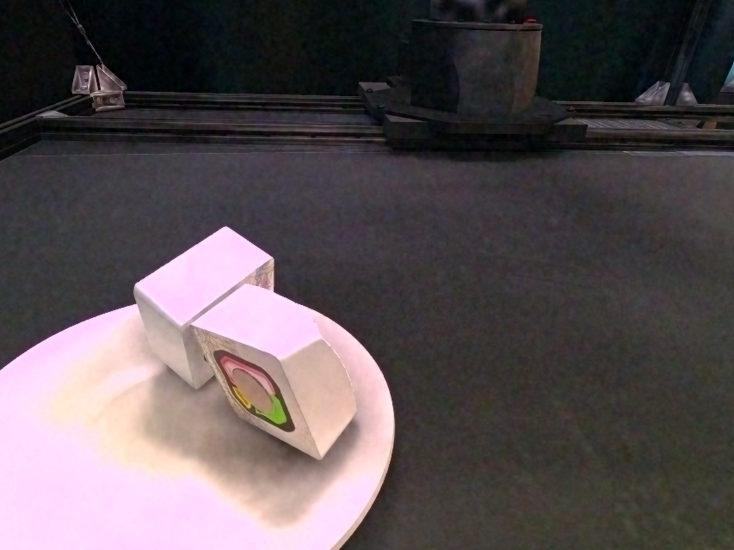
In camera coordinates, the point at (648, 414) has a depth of 0.165 m.
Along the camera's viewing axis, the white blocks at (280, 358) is 0.108 m out.
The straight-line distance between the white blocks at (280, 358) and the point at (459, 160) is 0.371 m.
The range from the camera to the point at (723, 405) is 0.172 m.
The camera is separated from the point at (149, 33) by 0.570 m.
